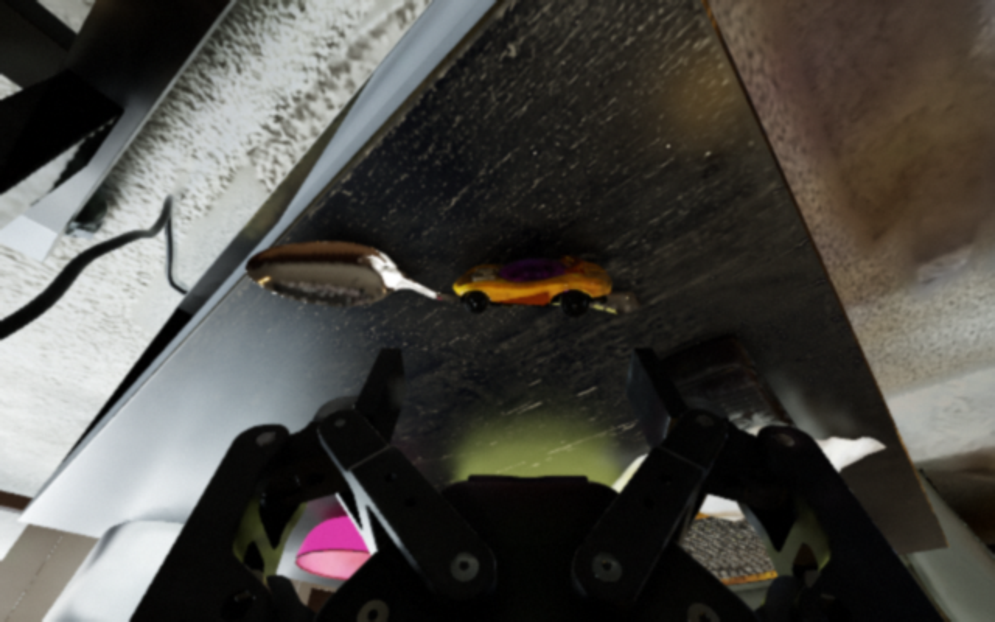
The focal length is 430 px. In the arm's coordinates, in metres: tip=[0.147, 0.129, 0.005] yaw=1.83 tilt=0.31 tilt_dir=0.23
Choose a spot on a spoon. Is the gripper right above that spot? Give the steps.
Spoon: at (322, 268)
Spot straight below the gripper: (513, 304)
Gap right in the image ~ -0.095 m
Gap up in the image ~ 0.001 m
Image right, in the arm's axes = (cos(yaw), sin(yaw)) = (cos(1.83), sin(1.83)) = (-0.256, 0.967)
Image up, in the arm's axes = (-sin(yaw), cos(yaw)) = (-0.967, -0.256)
Move = gap right * image right + gap up * image up = -0.095 * (-0.256, 0.967) + 0.001 * (-0.967, -0.256) = (0.023, -0.092) m
Goal = tip + move = (0.147, 0.129) + (0.023, -0.092) = (0.170, 0.037) m
Distance to move = sqrt(0.023**2 + (-0.092)**2) = 0.095 m
Lined up (within 0.02 m)? 0.095 >= 0.02, so no
